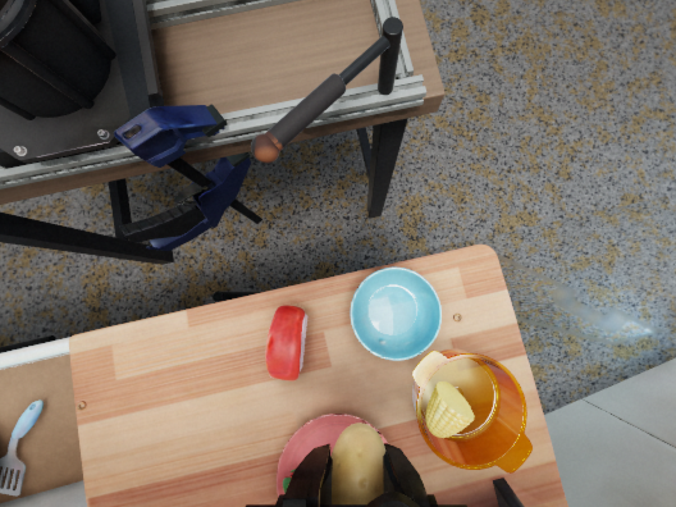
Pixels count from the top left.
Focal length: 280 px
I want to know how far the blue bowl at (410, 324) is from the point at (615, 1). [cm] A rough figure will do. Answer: 131 centimetres
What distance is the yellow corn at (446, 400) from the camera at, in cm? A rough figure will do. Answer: 20 centimetres
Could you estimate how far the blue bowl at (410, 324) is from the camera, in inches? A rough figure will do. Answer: 9 inches
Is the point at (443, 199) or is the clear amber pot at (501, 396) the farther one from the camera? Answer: the point at (443, 199)
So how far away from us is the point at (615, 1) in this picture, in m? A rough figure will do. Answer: 0.82 metres
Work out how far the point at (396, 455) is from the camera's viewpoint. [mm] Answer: 145 millimetres
